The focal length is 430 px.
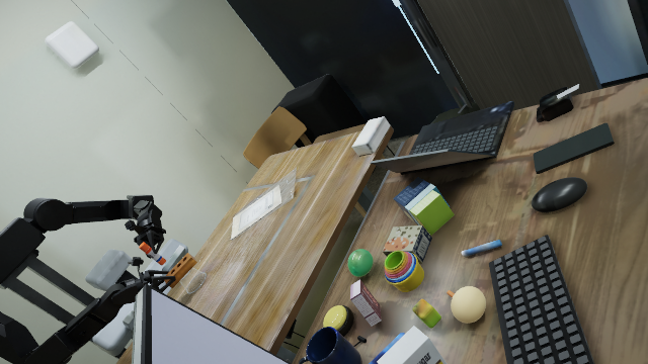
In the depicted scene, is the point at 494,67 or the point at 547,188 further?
the point at 494,67

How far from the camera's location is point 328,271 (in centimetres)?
259.3

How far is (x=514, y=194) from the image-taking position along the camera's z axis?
99.7 cm

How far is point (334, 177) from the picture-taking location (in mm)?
1461

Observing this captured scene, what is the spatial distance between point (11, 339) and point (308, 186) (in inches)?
42.48

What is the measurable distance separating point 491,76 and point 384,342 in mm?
1830

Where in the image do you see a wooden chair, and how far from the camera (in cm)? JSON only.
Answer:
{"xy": [274, 128], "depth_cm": 284.2}

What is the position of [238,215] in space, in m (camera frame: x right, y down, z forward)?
(-0.339, 0.135, 1.711)

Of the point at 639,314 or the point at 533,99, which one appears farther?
the point at 533,99

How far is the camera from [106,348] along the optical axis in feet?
5.601

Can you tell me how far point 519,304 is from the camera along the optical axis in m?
0.775

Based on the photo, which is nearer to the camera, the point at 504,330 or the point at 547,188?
the point at 504,330

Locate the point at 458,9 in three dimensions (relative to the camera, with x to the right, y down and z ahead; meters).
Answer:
(0.659, -0.848, 2.118)

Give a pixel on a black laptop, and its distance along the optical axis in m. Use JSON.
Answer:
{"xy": [448, 151], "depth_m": 0.991}

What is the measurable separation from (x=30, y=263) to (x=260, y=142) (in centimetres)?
143.6

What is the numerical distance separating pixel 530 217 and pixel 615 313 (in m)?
0.273

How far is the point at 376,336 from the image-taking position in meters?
0.950

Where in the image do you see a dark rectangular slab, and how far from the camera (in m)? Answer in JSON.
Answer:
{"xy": [593, 138], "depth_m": 0.960}

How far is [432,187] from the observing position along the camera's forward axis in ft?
3.511

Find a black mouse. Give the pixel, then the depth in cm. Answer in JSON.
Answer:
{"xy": [571, 193], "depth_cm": 87.4}

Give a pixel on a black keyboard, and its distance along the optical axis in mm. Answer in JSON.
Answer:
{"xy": [527, 288], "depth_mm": 785}

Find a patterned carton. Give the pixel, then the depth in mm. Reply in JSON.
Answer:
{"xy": [407, 243], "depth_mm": 1026}

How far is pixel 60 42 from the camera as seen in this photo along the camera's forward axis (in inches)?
85.16
